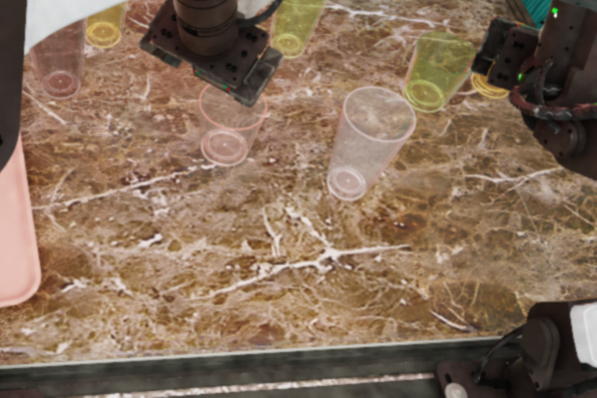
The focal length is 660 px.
Tip to tip, the clear glass at (386,117) measures about 145 mm.
The physical width of the clear glass at (386,117) comes out to 74 mm.
The clear glass at (386,117) has a depth from the camera of 790 mm.
The camera is separated from the short green glass at (451,55) by 939 mm.
